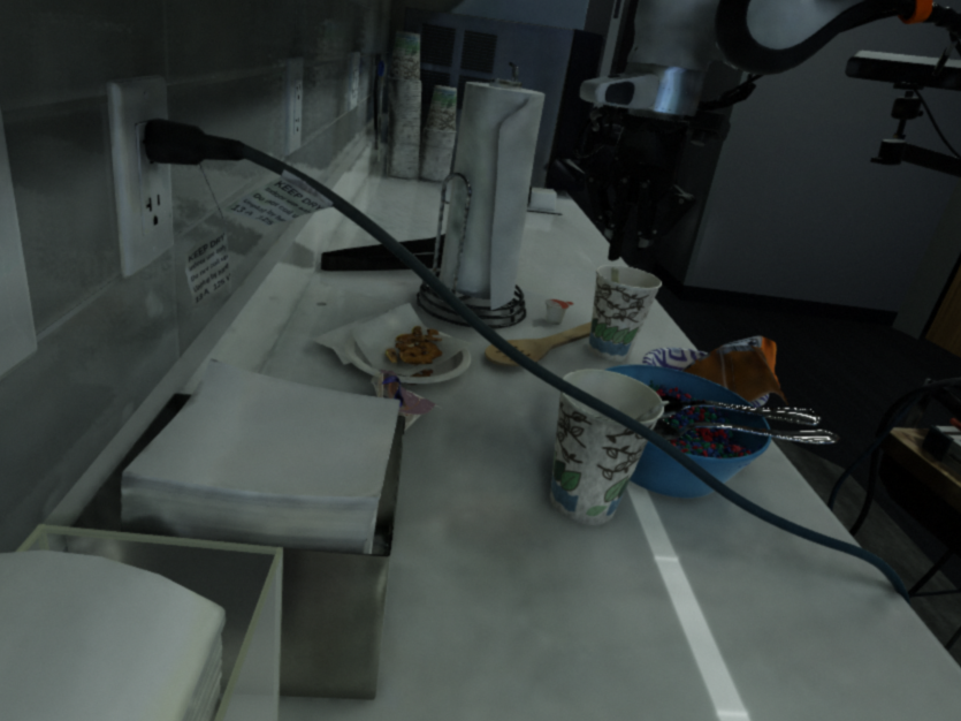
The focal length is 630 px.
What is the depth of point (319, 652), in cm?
35.9
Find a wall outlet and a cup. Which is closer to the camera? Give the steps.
Wall outlet: at (142, 235), depth ≈ 39.6 cm
Cup: at (620, 309), depth ≈ 82.2 cm
Depths: 39.6 < 82.2
Answer: wall outlet
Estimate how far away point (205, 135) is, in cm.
38.8
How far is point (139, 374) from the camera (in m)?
0.431
